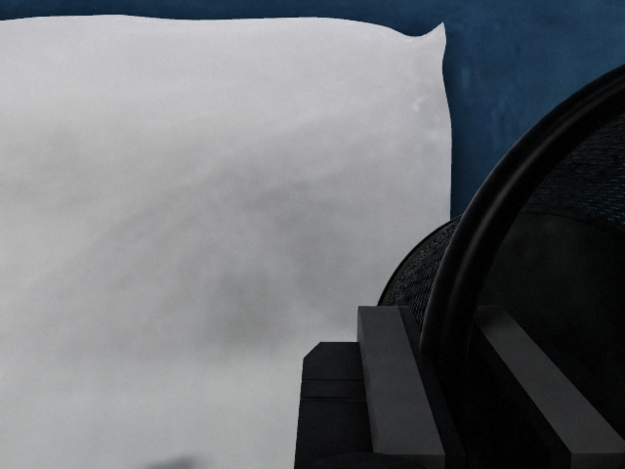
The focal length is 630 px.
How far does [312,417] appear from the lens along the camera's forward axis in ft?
0.202

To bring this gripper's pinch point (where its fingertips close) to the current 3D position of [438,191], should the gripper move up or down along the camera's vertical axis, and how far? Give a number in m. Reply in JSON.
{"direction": "up", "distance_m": 0.038}

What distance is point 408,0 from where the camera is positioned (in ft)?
0.914

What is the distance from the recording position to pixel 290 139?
248mm

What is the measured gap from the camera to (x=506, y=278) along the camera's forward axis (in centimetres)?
15.7

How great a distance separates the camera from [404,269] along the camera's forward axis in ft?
0.519

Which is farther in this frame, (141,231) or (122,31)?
(122,31)

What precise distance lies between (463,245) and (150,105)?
0.211 metres

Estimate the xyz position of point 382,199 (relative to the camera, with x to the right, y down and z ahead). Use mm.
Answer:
(28, -14, 248)

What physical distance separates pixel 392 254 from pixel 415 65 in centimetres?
7.6

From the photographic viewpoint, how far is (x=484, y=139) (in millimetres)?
265

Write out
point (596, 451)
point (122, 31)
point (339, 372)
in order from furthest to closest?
point (122, 31), point (339, 372), point (596, 451)

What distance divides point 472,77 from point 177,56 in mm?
126

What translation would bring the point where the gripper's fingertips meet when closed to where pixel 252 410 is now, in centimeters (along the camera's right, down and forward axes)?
(-3.8, 4.5, 15.4)

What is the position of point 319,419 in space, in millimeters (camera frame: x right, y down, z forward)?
(1, 18, 61)

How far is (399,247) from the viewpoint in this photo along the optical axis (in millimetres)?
246

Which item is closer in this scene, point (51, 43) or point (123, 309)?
point (123, 309)

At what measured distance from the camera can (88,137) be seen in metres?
0.251

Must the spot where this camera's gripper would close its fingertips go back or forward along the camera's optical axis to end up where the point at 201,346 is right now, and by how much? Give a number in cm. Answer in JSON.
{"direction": "forward", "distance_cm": 15.5}

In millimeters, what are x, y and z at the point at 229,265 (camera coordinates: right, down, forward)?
(-32, 12, 239)

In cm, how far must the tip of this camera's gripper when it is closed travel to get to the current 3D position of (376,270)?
16.5

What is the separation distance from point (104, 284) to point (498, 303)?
147 mm

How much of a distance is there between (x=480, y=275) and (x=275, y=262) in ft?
0.582

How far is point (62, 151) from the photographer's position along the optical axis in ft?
0.819

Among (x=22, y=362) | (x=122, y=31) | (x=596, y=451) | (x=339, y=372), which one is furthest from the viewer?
(x=122, y=31)

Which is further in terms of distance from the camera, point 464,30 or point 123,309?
point 464,30

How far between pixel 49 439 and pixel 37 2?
188 millimetres
